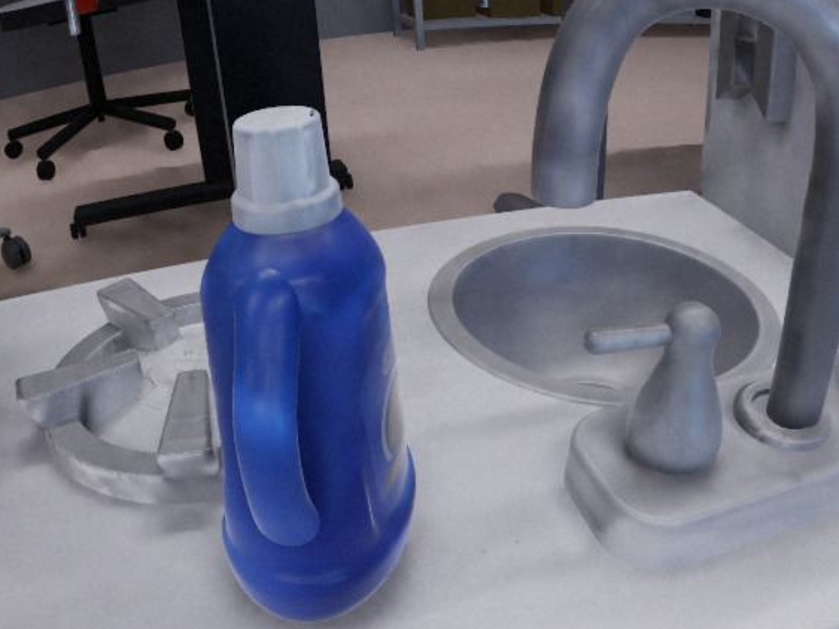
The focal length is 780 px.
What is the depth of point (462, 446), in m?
0.264
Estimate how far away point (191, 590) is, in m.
0.223
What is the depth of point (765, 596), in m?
0.192
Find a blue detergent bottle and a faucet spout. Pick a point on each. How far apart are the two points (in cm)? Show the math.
Blue detergent bottle: pixel (292, 343), depth: about 16.3 cm
Faucet spout: pixel (584, 43), depth: about 17.6 cm
Offset in the image plane: about 10.7 cm
Depth offset = 17.6 - 16.3 = 1.3 cm
Total distance = sqrt(offset in the image plane^2 + depth offset^2) = sqrt(10.7^2 + 1.3^2) = 10.8 cm
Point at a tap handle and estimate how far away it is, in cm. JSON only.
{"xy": [684, 443], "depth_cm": 20.4}
